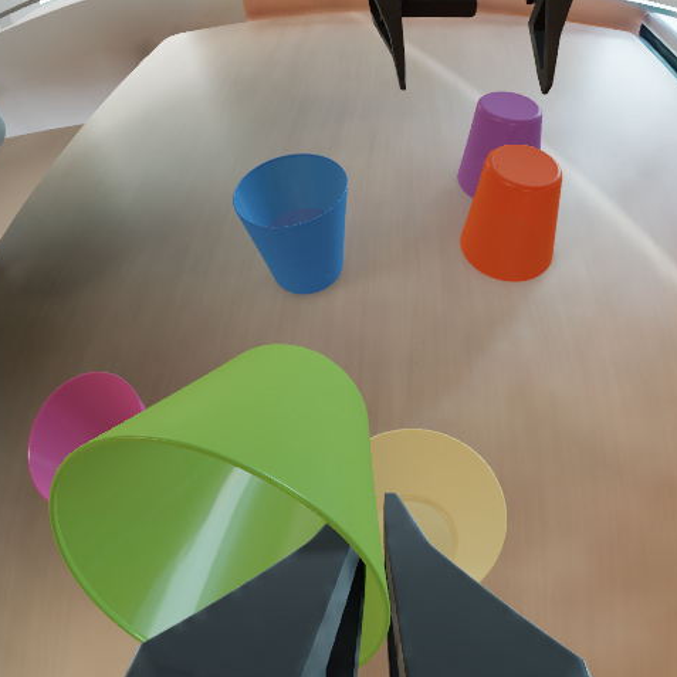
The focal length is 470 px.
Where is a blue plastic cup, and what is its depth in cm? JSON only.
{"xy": [304, 256], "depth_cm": 30.4}
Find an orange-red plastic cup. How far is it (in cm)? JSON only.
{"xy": [501, 234], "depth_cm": 32.3}
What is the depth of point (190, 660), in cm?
3.6
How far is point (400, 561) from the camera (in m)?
0.067
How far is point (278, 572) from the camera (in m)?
0.061
